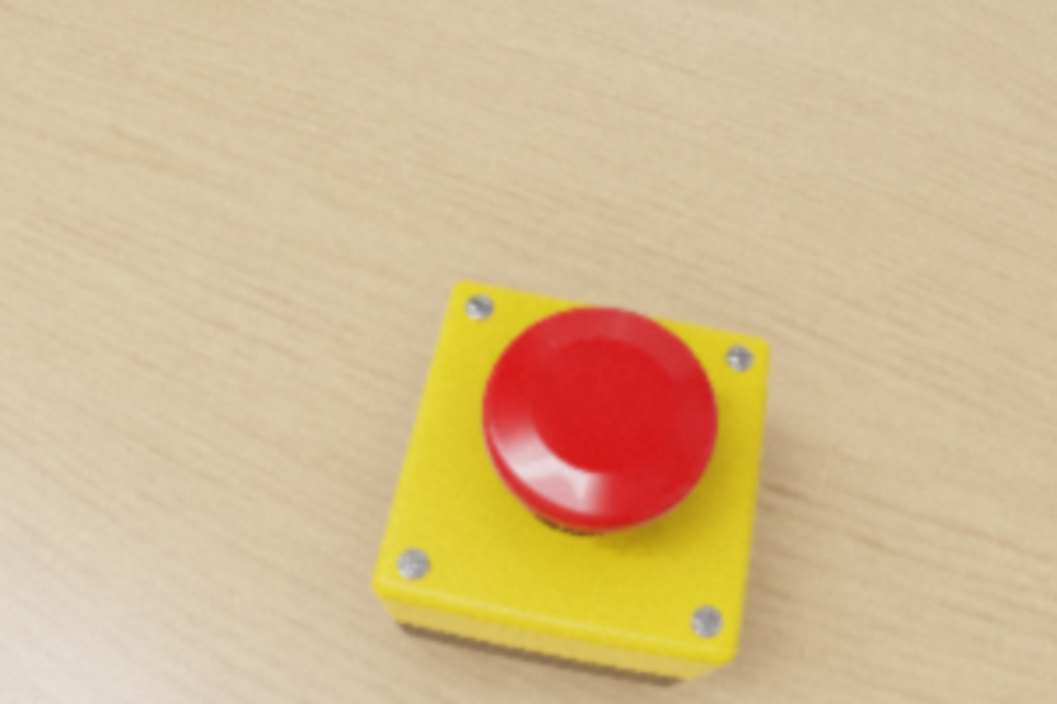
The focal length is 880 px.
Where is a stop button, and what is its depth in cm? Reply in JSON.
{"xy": [530, 488], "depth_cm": 13.6}
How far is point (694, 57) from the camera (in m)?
0.294
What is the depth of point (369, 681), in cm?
19.7
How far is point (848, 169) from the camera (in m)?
0.271
